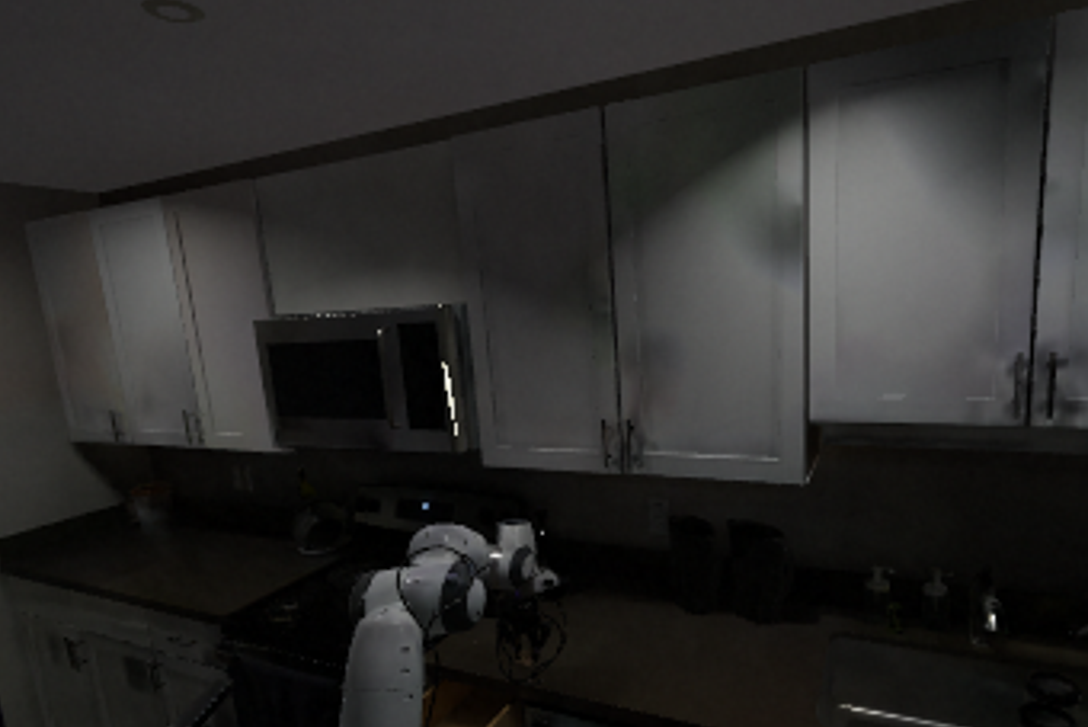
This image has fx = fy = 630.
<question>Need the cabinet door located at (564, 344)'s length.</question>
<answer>0.91 meters</answer>
